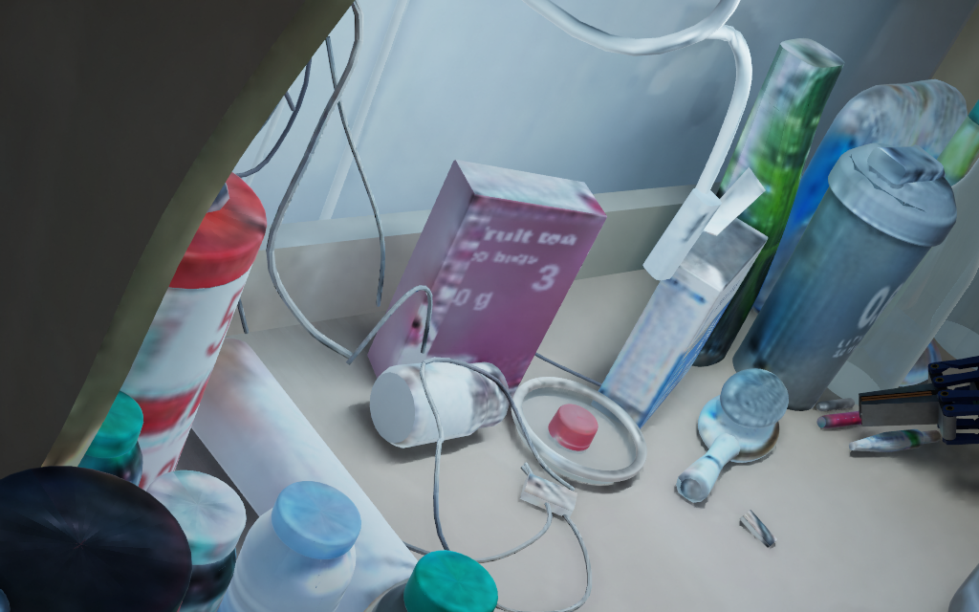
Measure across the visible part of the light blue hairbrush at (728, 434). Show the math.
True span ≈ 5.3 cm
Edge pixels: (701, 411), (756, 459)
Apparent span = √((756 - 701)² + (459 - 411)²) = 73 px
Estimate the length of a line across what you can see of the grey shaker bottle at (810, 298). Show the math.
True span ≈ 7.9 cm
Edge pixels: (778, 279), (866, 332)
Apparent span = √((866 - 778)² + (332 - 279)²) = 103 px
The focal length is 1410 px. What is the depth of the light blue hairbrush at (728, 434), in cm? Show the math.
Depth = focal length · true span / apparent span = 1410 · 5.3 / 73 = 102.4 cm
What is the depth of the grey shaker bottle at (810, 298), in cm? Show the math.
Depth = focal length · true span / apparent span = 1410 · 7.9 / 103 = 108.1 cm
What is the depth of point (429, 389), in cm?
86.4
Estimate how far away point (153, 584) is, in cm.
56.6
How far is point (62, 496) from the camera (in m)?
0.585
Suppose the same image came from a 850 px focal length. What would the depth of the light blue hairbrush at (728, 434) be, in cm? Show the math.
Depth = focal length · true span / apparent span = 850 · 5.3 / 73 = 61.7 cm
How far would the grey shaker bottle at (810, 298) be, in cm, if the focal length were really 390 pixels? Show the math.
Depth = focal length · true span / apparent span = 390 · 7.9 / 103 = 29.9 cm
